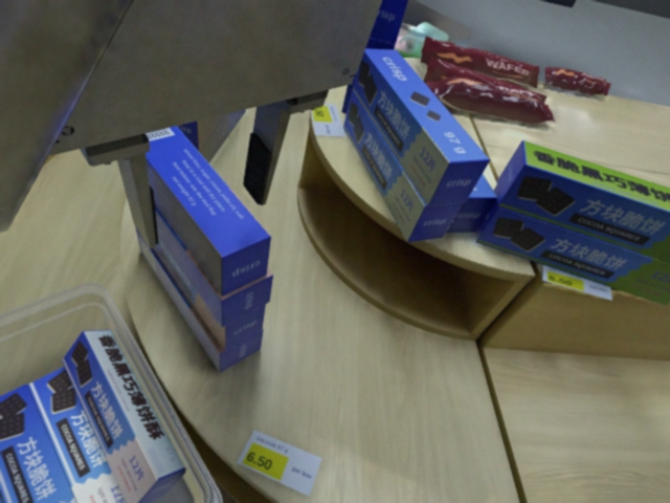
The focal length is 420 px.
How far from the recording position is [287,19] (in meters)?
0.185

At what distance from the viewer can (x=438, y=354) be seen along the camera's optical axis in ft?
1.795

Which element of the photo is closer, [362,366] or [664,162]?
[362,366]

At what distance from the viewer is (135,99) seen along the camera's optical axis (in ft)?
0.551

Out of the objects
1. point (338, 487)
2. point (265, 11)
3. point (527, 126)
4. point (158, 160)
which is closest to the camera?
point (265, 11)

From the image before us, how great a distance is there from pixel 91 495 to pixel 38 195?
22.24 inches

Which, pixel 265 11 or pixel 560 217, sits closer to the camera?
pixel 265 11

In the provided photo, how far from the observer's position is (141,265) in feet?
1.792

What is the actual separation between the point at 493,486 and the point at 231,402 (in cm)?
29.8

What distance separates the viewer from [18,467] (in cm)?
45.9

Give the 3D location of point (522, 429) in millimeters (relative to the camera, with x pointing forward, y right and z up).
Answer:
(503, 226, -213)

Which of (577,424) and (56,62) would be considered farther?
(577,424)

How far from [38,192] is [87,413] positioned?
0.490m

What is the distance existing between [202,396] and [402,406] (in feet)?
0.746

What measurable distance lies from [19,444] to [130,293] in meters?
0.201

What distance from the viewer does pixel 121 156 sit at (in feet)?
0.621

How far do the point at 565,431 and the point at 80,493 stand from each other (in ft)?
1.851

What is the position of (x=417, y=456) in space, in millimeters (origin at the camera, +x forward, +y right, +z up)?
(458, 90, -224)

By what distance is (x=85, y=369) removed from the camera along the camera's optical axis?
19.98 inches

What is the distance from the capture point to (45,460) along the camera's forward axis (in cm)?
46.8

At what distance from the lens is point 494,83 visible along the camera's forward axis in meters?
0.694

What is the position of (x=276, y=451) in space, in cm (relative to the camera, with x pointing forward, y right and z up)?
(43.2, -6.0, -20.6)

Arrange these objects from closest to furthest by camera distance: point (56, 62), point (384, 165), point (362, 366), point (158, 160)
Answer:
point (56, 62), point (158, 160), point (384, 165), point (362, 366)
